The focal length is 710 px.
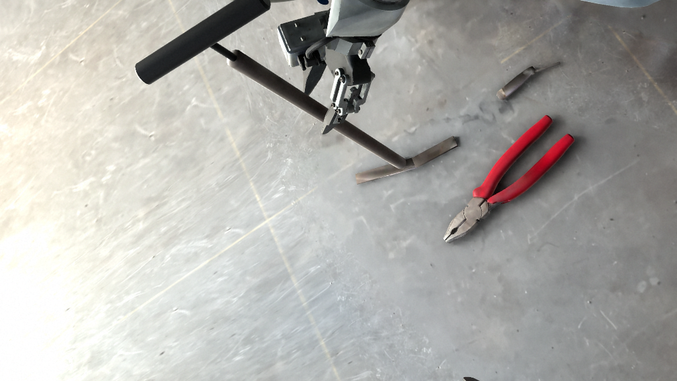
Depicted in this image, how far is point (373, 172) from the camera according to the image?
44.73 inches

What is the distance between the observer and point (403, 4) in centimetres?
71.0

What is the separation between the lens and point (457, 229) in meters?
1.042

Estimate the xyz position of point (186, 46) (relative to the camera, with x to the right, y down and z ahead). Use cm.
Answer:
(-14.3, -13.6, 66.8)

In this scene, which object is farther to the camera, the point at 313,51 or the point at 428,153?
the point at 428,153

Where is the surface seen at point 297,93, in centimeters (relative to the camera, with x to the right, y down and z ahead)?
(-4.8, -11.1, 81.6)

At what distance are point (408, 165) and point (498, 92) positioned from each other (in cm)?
17.5

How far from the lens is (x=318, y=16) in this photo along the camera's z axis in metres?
0.747

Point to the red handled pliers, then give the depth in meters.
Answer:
(515, 151), 1.025 meters

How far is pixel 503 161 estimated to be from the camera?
3.379 feet

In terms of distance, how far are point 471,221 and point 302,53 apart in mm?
424

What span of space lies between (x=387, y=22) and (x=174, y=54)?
0.212 m

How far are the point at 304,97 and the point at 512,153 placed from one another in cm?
35.5

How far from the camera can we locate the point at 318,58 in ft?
2.411

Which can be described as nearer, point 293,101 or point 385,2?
point 385,2

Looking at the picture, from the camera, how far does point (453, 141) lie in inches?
42.71

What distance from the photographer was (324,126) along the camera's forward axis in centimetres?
84.9

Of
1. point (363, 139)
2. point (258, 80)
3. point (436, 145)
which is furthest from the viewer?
point (436, 145)
